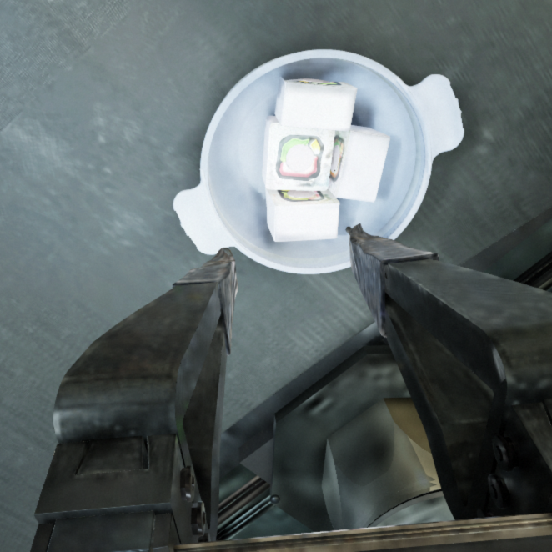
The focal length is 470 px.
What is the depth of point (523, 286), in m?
0.093
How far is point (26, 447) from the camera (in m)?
0.378
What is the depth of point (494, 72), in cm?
28.1
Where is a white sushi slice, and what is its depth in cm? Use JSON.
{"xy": [309, 100], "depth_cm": 24.0}
